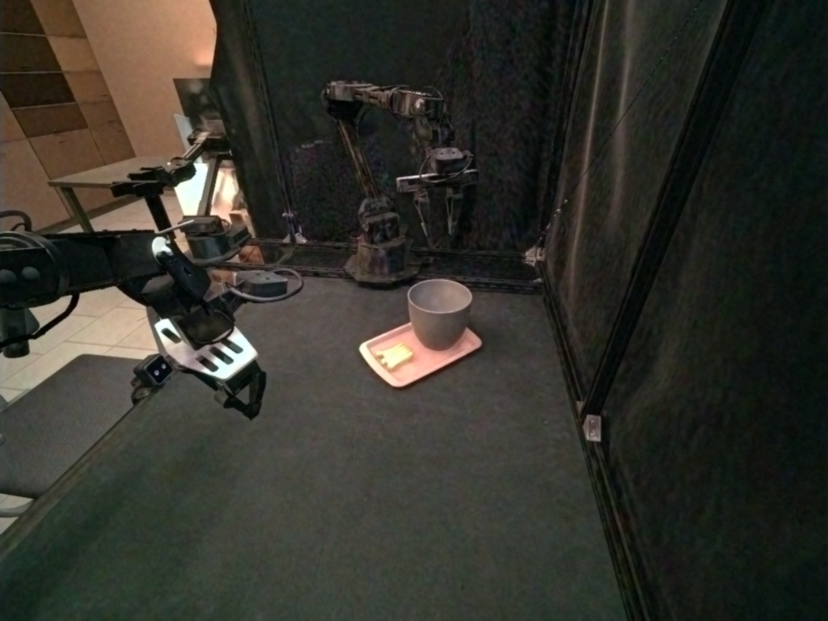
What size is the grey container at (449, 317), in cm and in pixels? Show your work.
True span ≈ 14.7 cm
Opposite edges: (439, 279), (439, 350)
Span in the image = 350 − 279 = 71 px
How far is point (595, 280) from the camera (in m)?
0.646
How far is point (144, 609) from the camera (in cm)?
39.0
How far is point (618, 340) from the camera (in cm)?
46.5
